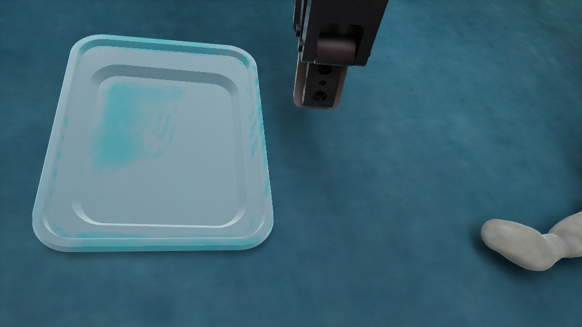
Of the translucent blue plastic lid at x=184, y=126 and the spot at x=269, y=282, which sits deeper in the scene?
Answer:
translucent blue plastic lid at x=184, y=126
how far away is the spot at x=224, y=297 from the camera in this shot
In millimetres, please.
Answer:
231
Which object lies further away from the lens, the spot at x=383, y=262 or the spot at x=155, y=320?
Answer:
spot at x=383, y=262
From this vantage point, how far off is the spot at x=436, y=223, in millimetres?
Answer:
283
